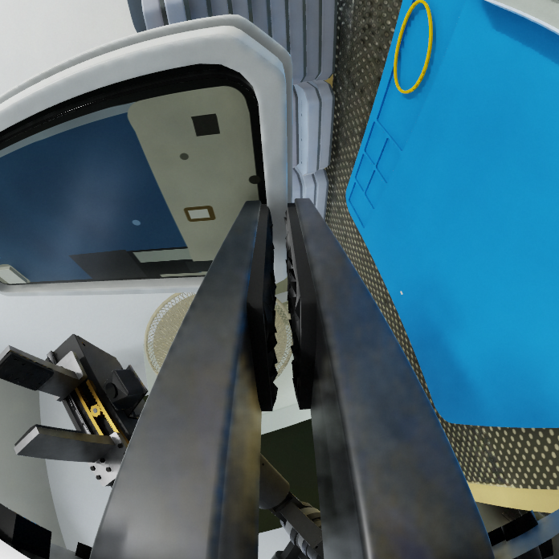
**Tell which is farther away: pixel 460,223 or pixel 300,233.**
pixel 460,223

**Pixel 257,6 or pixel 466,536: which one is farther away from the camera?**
Pixel 257,6 is farther.

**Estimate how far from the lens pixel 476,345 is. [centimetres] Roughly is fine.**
Close to 13 cm.

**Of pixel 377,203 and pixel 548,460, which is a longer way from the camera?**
The farther one is pixel 377,203.

